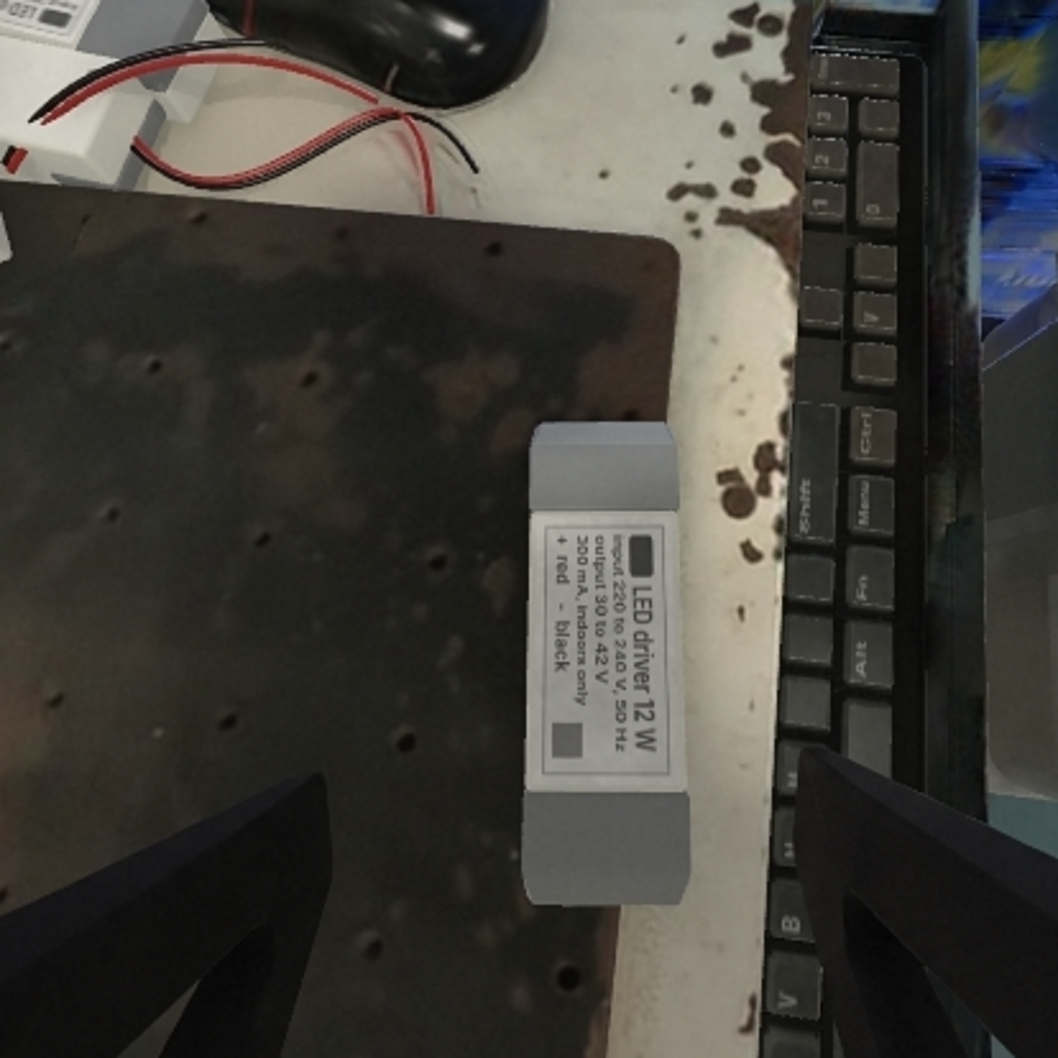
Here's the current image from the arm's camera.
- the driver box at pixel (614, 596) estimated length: 91 millimeters
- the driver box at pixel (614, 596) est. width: 30 millimeters
